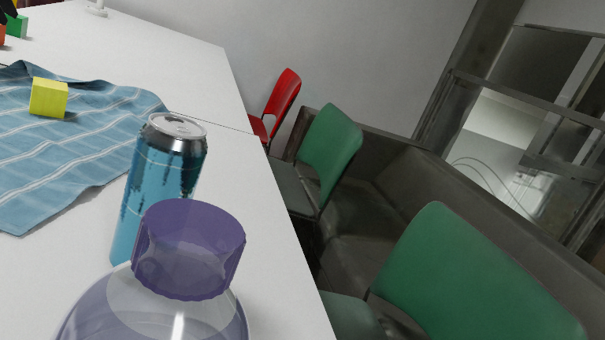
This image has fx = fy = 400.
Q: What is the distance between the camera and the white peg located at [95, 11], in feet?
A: 5.8
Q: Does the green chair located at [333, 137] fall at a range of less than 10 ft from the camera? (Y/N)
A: Y
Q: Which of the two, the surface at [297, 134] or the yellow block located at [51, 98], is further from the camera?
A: surface at [297, 134]
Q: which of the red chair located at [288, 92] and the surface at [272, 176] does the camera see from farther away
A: red chair located at [288, 92]
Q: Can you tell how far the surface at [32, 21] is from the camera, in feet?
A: 4.1
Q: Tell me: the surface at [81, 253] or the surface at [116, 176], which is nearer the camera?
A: surface at [81, 253]
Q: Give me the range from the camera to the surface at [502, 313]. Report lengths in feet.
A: 2.4
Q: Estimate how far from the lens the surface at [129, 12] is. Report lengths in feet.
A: 7.4
